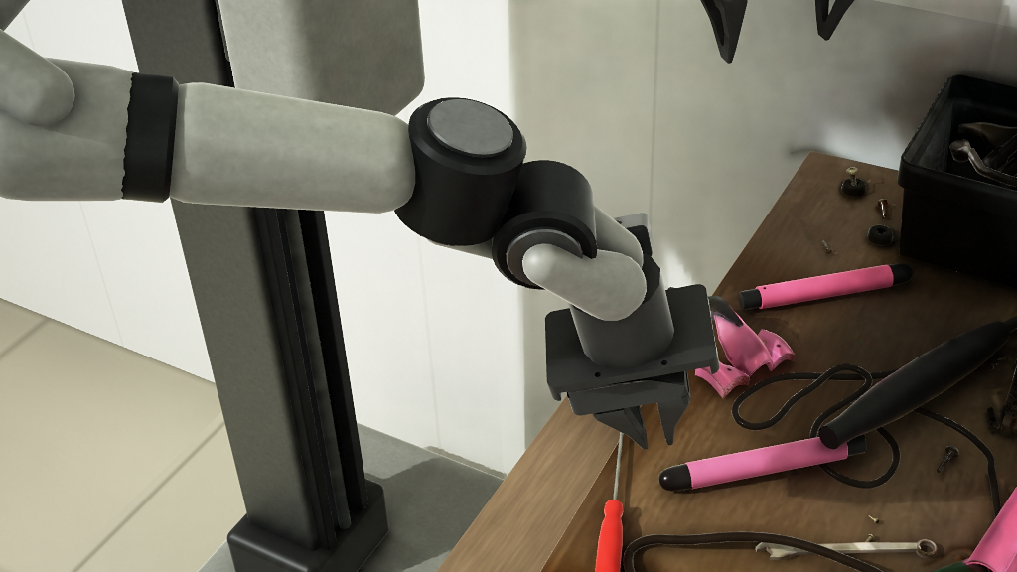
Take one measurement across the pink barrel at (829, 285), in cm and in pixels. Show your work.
Actual size ≈ 15.3 cm
Edge pixels: (739, 301), (912, 271)
Size in the image = sqrt((912 - 739)^2 + (301 - 271)^2) = 176 px
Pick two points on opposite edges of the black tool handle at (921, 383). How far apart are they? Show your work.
Actual size ≈ 3.2 cm
Edge pixels: (909, 362), (931, 399)
Size in the image = sqrt((931 - 909)^2 + (399 - 362)^2) = 43 px
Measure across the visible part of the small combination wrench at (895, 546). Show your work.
Actual size ≈ 7.3 cm
Edge pixels: (827, 543), (937, 549)
Size in the image = sqrt((937 - 827)^2 + (549 - 543)^2) = 110 px
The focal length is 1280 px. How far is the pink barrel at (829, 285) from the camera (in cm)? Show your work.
Distance from the camera = focal length * actual size / size in the image = 1280 * 15.3 / 176 = 111.3 cm
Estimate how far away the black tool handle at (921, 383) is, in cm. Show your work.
Distance from the camera = focal length * actual size / size in the image = 1280 * 3.2 / 43 = 95.3 cm
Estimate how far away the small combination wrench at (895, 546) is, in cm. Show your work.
Distance from the camera = focal length * actual size / size in the image = 1280 * 7.3 / 110 = 84.9 cm
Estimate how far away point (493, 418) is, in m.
1.809
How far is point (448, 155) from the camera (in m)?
0.652
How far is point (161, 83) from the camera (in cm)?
62.9
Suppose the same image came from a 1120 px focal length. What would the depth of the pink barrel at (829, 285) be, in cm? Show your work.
Distance from the camera = focal length * actual size / size in the image = 1120 * 15.3 / 176 = 97.4 cm
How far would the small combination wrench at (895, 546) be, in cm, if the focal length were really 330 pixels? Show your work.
Distance from the camera = focal length * actual size / size in the image = 330 * 7.3 / 110 = 21.9 cm
